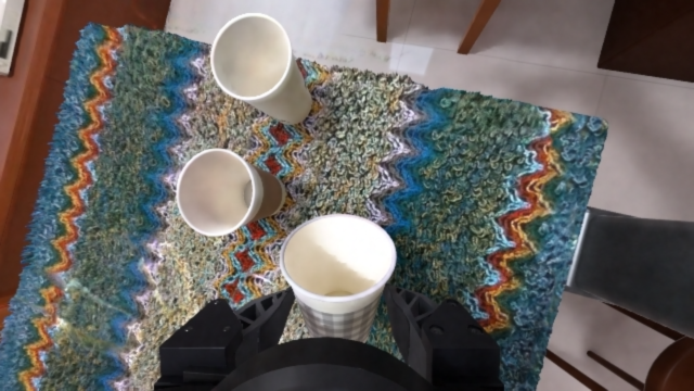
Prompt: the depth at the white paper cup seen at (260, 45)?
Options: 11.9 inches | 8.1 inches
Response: 8.1 inches

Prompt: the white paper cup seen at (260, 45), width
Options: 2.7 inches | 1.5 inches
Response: 2.7 inches

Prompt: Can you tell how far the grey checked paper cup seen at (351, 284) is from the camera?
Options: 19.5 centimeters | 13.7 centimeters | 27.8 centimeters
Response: 19.5 centimeters

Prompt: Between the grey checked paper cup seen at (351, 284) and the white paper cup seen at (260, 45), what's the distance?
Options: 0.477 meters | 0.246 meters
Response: 0.246 meters

